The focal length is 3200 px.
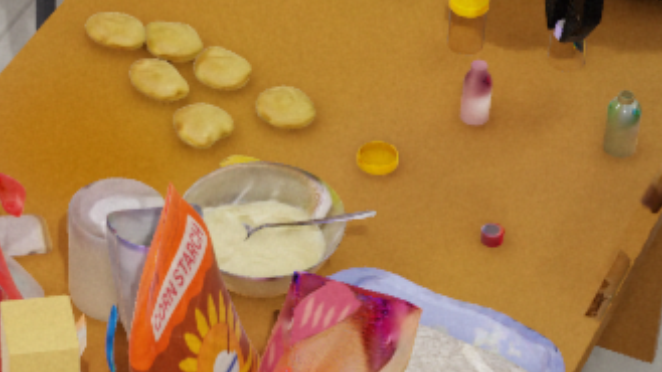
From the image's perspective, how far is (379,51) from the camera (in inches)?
142.42

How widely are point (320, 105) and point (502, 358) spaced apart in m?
0.48

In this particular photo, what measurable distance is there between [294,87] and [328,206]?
272 millimetres

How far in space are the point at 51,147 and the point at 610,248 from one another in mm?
612

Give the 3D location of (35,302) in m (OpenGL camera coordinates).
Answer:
(-0.261, -0.103, -2.816)

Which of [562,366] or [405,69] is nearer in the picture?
[562,366]

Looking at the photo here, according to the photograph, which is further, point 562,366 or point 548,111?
point 548,111

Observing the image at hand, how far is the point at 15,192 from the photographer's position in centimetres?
313.7

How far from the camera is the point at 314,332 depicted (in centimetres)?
305.3

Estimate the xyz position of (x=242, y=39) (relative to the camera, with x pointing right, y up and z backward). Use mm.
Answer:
(-100, 166, -3622)

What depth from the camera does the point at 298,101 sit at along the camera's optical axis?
350.6 centimetres

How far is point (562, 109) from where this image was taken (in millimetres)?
3554

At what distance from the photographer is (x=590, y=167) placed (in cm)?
348.0

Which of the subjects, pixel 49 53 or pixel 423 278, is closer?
pixel 423 278

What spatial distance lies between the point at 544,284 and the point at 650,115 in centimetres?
31.4

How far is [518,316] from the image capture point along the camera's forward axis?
329.3cm

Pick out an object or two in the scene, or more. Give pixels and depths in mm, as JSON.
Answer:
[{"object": "orange cornstarch package", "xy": [182, 302], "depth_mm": 3019}]

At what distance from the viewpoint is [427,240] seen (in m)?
3.38
